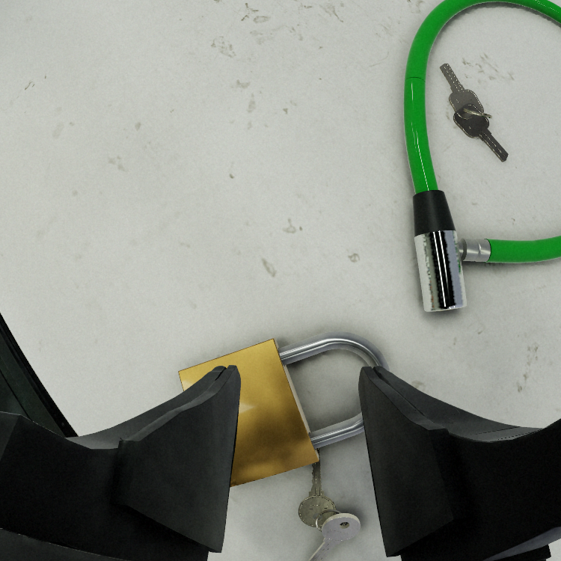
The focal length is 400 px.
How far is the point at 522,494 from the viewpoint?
0.142 feet

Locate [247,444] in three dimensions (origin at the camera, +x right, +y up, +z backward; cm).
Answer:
(-1.7, -8.2, -18.6)

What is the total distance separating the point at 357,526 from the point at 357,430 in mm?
58

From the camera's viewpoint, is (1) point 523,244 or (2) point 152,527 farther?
(1) point 523,244

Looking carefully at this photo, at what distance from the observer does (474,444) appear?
60 mm

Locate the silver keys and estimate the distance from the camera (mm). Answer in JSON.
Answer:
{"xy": [317, 495], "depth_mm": 196}

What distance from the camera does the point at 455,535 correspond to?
65mm

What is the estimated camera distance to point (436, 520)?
0.065 meters

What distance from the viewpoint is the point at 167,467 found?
68 millimetres

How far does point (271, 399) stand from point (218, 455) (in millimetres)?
83

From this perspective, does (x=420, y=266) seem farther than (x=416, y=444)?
Yes

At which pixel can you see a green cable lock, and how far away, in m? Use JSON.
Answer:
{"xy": [444, 275], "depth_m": 0.181}

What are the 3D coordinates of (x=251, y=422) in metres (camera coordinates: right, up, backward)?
(-0.014, -0.070, -0.187)

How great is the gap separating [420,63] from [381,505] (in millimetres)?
224

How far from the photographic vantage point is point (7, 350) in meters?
0.222

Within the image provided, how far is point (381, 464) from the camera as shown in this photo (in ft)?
0.356

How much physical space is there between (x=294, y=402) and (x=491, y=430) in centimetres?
12.7

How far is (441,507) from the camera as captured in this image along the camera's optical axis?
0.207 ft
